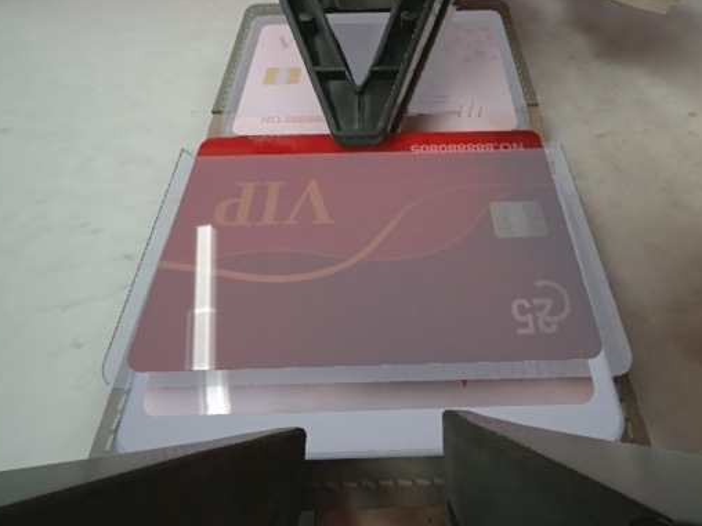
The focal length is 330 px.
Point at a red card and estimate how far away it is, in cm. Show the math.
Location: (511, 142)
Edge pixels: (199, 147), (541, 138)
Span in pixels = sqrt((541 - 199)**2 + (147 - 138)**2) = 342 px
Real span ~ 8.6 cm
Depth = focal length * real span / span in pixels = 330 * 8.6 / 342 = 8.3 cm
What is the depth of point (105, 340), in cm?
7.7
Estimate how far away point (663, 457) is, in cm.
2.0
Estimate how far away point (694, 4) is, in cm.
16.6
